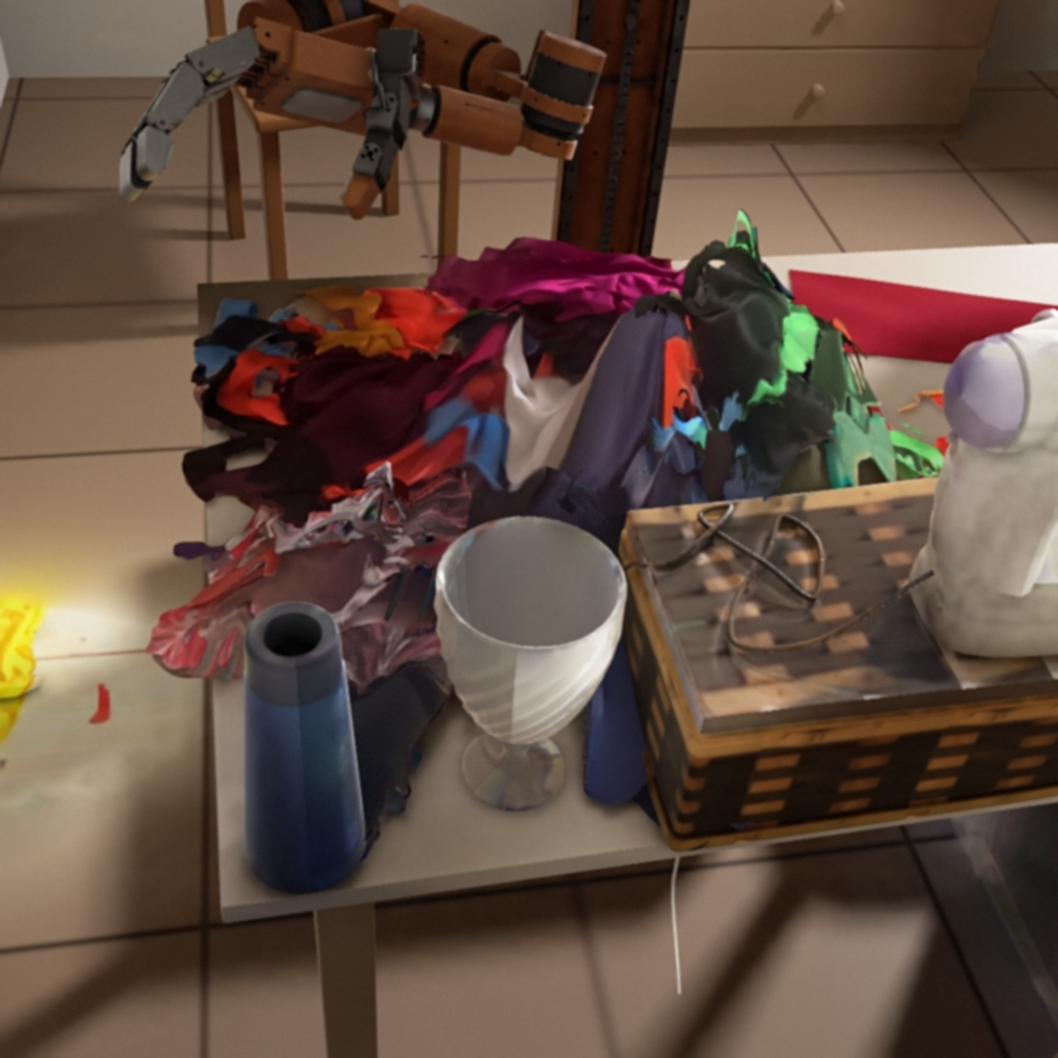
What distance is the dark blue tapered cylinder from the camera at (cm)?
68.0 cm from the camera.

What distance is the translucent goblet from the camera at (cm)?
78.5 cm from the camera.

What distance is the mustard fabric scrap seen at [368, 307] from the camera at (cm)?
115.7 cm from the camera.

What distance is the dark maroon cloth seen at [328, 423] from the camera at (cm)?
103.4 cm from the camera.

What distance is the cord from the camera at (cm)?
79.8 cm from the camera.

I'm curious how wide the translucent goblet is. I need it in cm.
Looks like 9.1 cm.

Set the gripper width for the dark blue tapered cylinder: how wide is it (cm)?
Maybe 6.0 cm.

